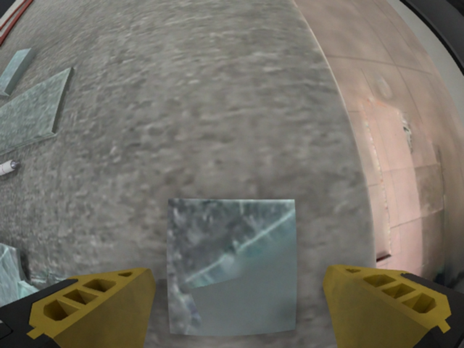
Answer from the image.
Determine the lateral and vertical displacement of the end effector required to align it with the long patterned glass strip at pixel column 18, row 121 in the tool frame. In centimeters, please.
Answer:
Left by 21.2 centimeters and up by 8.7 centimeters
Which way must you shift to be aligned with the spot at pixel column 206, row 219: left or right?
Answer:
Left
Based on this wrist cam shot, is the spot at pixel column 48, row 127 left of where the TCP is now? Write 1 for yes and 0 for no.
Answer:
1
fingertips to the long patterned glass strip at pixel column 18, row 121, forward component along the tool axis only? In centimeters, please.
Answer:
About 5.7 centimeters
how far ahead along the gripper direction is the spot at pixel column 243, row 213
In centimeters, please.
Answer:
About 1.9 centimeters
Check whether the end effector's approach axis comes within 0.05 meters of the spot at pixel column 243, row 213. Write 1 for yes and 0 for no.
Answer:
1
